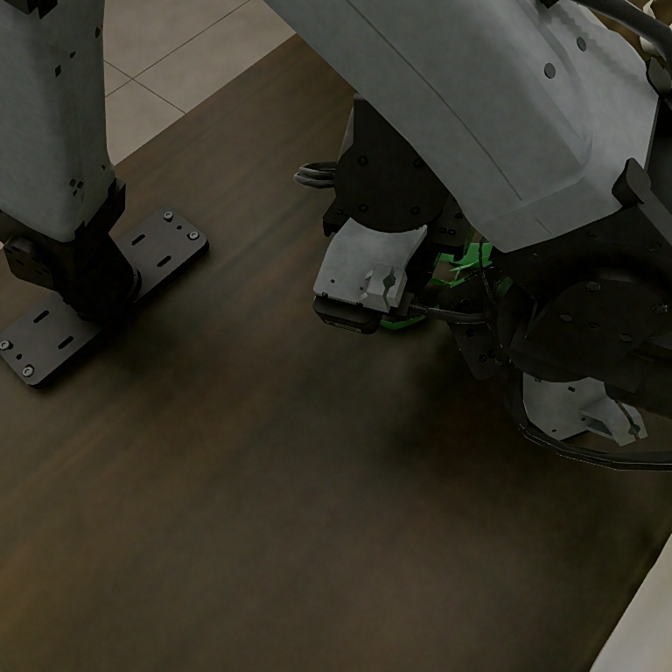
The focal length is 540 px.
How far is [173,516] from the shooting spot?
0.405 m

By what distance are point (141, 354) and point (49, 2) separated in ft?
1.034

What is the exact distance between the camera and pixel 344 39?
15.7 cm

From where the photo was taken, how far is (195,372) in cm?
46.1

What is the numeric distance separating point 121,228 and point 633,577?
1.724 ft

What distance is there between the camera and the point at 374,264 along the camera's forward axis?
345mm

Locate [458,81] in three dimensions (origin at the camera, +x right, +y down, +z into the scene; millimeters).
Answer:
(35, -72, 154)

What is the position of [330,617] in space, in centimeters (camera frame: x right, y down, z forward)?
(-0.4, 18.8, 36.5)

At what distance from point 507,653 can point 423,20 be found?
0.360m

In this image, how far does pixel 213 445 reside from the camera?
1.407ft

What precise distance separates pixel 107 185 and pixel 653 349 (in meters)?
0.334

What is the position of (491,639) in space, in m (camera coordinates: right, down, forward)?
(0.100, 0.195, 0.351)

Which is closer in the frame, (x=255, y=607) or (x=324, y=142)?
(x=255, y=607)

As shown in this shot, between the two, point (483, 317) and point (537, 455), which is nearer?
point (483, 317)

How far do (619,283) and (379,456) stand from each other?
0.874ft

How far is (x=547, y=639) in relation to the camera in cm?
34.8

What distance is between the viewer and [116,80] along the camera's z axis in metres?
1.860

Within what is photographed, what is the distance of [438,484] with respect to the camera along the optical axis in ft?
1.313

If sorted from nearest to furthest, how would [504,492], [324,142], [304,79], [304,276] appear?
[504,492]
[304,276]
[324,142]
[304,79]

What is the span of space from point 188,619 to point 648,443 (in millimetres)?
352

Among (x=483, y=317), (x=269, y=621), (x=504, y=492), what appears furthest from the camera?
(x=504, y=492)

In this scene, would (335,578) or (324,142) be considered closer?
(335,578)

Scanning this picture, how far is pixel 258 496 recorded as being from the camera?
16.02 inches
